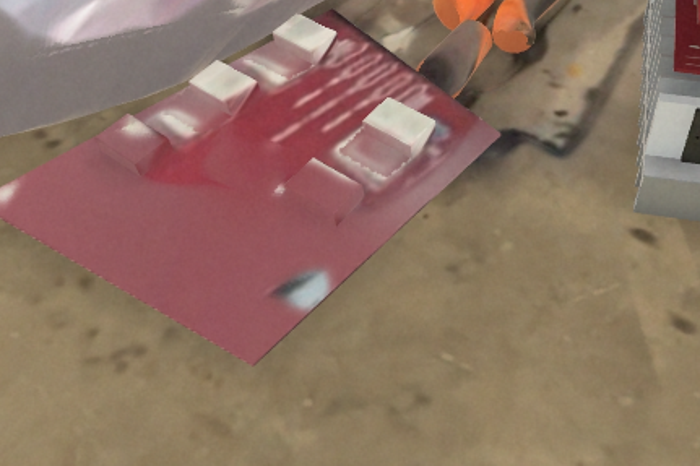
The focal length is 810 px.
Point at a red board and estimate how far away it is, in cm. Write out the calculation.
Position in the image: (202, 164)
Endpoints: (113, 284), (375, 40)
Span in pixels = √((375 − 113)² + (284 − 40)²) = 358 px
True span ≈ 13.2 cm
Distance = focal length × true span / span in pixels = 810 × 13.2 / 358 = 29.9 cm
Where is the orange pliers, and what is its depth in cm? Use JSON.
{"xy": [466, 51], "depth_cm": 32.4}
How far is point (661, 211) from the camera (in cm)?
29.0
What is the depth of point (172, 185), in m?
0.28
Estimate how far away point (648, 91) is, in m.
0.30
